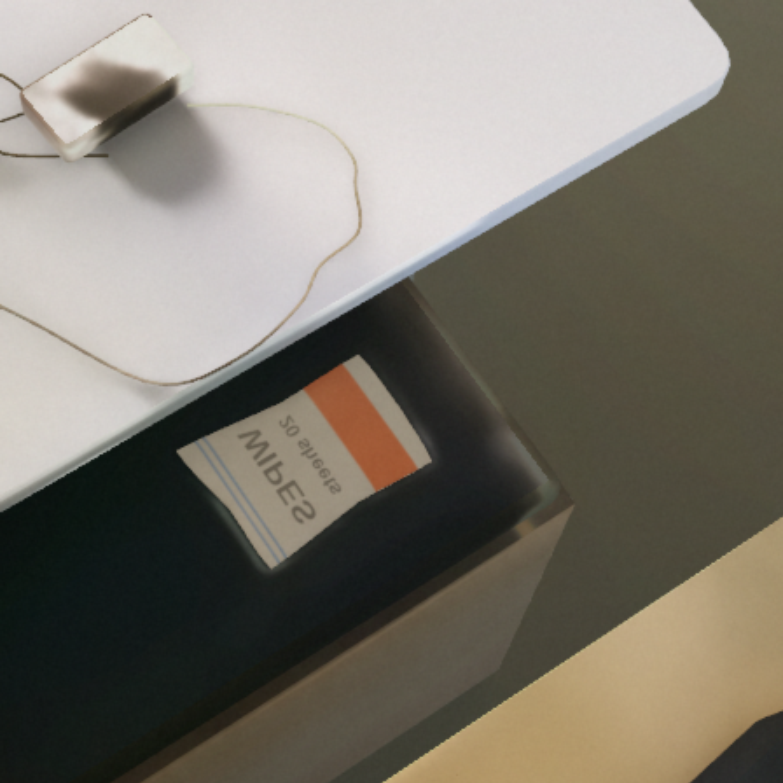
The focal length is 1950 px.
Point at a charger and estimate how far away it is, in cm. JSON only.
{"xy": [95, 91], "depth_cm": 151.2}
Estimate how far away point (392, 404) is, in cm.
162.1
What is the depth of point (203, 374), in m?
1.462
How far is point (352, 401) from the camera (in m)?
1.616
